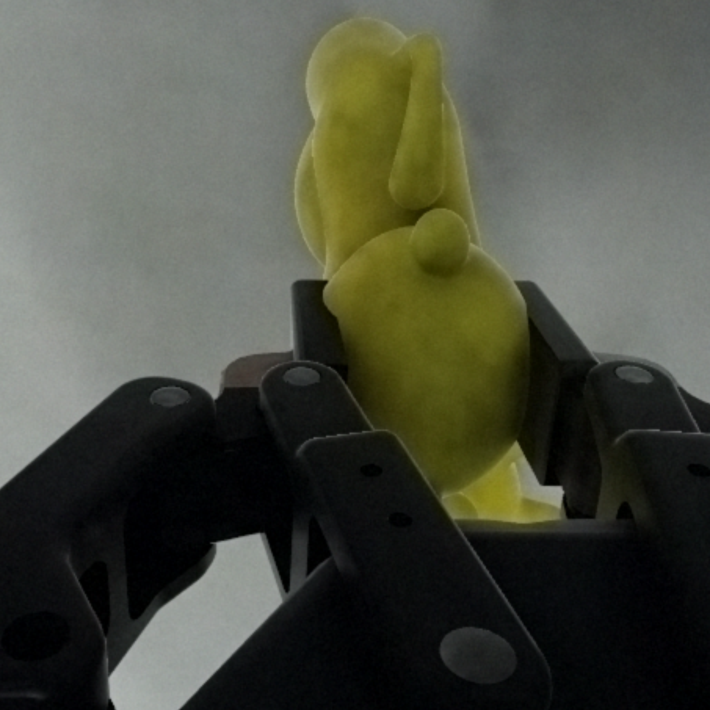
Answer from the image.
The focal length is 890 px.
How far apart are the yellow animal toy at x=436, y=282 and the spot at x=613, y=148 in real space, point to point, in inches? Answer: 5 inches
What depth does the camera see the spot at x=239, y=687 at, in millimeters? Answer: 75 millimeters
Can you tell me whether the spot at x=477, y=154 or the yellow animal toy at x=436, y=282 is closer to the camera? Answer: The yellow animal toy at x=436, y=282
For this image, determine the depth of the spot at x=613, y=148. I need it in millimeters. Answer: 250 millimeters
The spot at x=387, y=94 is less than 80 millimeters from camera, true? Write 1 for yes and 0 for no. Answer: 0
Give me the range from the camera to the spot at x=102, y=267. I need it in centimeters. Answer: 25 centimeters
